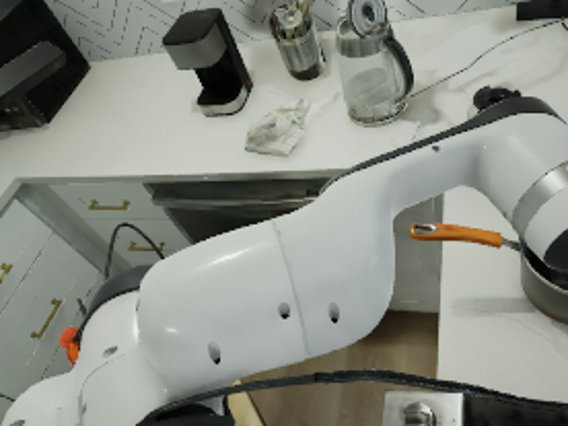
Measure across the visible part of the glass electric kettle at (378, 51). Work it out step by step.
True size: about 15.5 cm
Endpoints: (337, 60), (403, 47)
Size in the image = sqrt((403 - 337)^2 + (60 - 47)^2) = 67 px
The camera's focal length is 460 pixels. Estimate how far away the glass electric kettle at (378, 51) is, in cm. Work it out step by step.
Depth = focal length * true size / size in the image = 460 * 15.5 / 67 = 106.4 cm
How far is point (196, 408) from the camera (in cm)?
32.9
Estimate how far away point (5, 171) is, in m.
1.517
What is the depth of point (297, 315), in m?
0.302
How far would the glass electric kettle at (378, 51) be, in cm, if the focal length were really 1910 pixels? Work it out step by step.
Depth = focal length * true size / size in the image = 1910 * 15.5 / 67 = 441.9 cm
